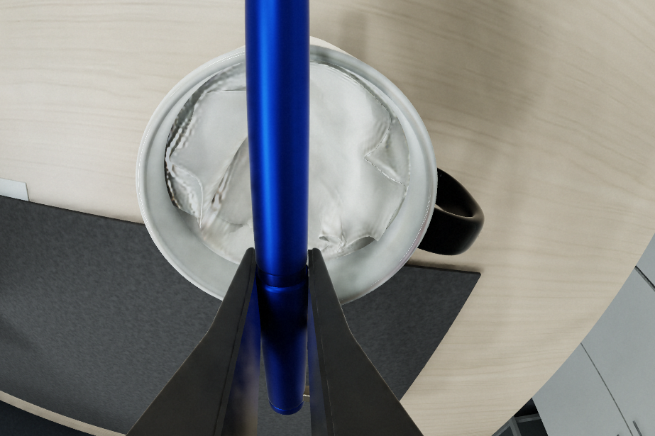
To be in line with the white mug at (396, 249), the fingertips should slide 3.3 cm right.
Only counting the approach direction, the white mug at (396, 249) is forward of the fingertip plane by 1.3 cm.
